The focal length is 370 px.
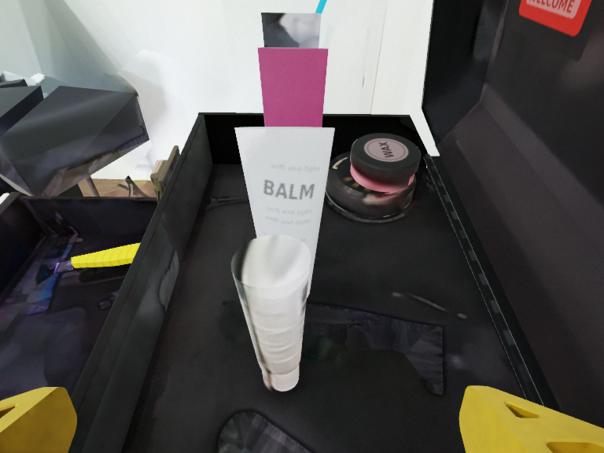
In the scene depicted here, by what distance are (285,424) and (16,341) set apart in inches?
10.28

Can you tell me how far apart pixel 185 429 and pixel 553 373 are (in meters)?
0.203

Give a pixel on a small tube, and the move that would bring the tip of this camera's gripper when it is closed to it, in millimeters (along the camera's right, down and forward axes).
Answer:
(266, 270), offset (-6, -24, 55)

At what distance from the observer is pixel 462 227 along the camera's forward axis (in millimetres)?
299

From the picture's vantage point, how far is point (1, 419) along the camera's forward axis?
73mm

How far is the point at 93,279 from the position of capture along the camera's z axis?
366mm

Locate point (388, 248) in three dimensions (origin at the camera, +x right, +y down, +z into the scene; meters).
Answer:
(0.072, 0.018, 0.304)

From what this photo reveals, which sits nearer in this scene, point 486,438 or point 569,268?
point 486,438

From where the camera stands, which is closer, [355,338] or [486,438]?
[486,438]

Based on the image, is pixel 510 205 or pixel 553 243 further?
pixel 510 205

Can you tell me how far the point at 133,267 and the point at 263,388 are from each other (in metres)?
0.105

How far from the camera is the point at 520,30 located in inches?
10.51

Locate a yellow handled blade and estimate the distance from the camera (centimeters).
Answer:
[116,253], 37.8 centimeters

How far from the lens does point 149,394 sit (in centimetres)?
21.7

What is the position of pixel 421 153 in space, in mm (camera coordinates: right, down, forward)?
(124, -75, 381)

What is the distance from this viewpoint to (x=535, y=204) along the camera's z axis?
0.249m

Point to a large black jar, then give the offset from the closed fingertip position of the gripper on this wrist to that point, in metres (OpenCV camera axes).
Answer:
[355, 198], offset (0.055, -0.066, 0.231)

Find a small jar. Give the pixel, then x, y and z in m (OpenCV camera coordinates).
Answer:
[378,160], at (0.066, -0.056, 0.316)

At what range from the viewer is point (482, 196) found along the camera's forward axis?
29.4 centimetres

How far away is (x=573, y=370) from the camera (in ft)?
0.631
